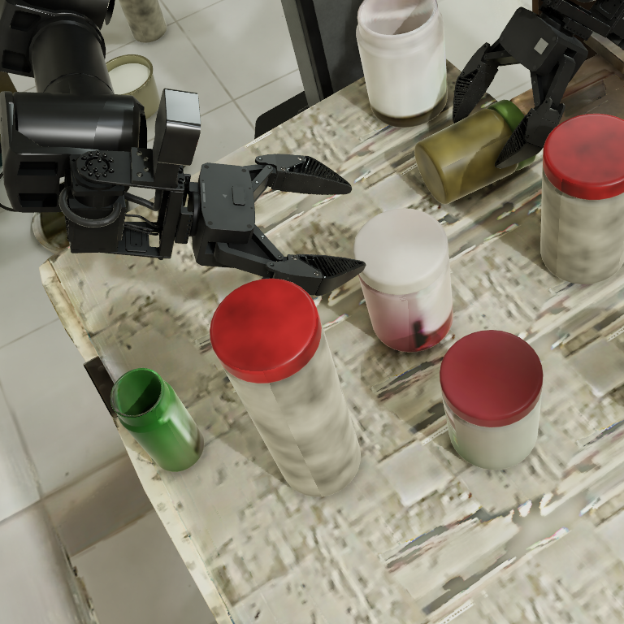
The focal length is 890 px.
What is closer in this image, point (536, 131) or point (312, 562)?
point (312, 562)

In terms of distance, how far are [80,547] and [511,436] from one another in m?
1.177

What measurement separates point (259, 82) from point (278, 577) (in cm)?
178.0

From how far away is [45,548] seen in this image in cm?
175.3

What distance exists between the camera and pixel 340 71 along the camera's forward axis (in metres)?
1.571

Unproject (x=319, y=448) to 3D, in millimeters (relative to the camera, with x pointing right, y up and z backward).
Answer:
(7, -123, -804)

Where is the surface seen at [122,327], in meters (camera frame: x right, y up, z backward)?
(-0.226, -0.019, -1.061)

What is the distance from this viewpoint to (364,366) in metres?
0.972

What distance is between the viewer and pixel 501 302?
982mm

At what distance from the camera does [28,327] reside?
2067mm

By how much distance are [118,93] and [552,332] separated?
1.693 m

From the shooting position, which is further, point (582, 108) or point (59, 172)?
point (582, 108)

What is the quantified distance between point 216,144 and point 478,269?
1418 mm

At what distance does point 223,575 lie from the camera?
87.6 cm

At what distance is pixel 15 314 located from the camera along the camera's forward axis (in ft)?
6.865

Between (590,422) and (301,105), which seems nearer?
(590,422)

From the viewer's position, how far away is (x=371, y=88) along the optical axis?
111.6 centimetres
